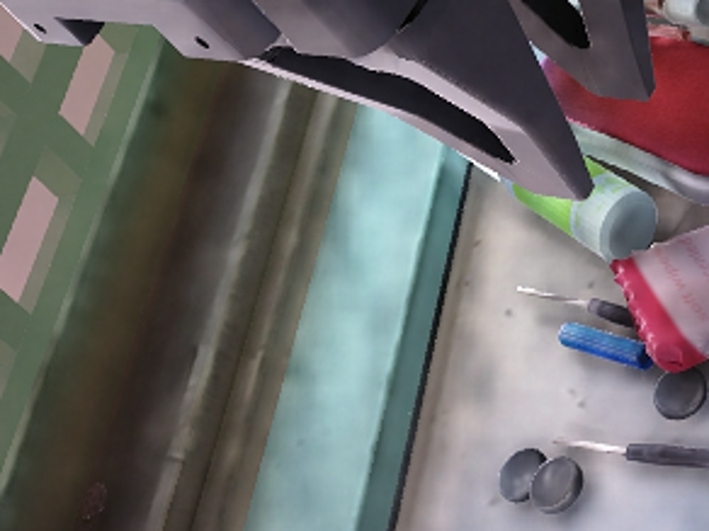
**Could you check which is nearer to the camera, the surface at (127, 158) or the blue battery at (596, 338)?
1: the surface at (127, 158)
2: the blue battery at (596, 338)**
2

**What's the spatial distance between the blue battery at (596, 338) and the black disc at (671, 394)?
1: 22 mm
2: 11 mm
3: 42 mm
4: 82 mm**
3

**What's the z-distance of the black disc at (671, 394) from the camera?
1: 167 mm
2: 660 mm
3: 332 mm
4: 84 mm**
2

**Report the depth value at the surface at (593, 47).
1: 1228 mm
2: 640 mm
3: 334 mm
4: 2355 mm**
3

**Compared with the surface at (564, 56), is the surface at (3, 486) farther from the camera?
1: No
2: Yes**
2

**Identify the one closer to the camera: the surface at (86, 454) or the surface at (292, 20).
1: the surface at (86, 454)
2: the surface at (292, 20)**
2

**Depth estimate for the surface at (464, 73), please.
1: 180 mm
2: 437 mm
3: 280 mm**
3

